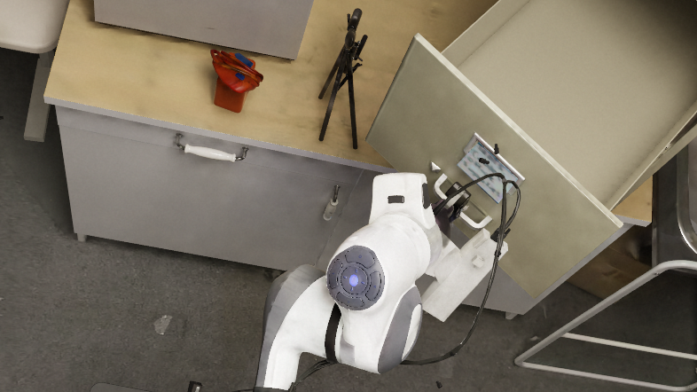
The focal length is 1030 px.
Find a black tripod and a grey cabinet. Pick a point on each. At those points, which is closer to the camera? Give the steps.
Black tripod: pixel (345, 64), depth ≈ 191.7 cm
Grey cabinet: pixel (223, 202), depth ≈ 234.8 cm
Compare the depths: 191.7 < 234.8
Answer: black tripod
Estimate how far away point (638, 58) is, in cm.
174.2
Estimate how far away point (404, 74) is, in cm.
135.5
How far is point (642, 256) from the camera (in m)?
2.861
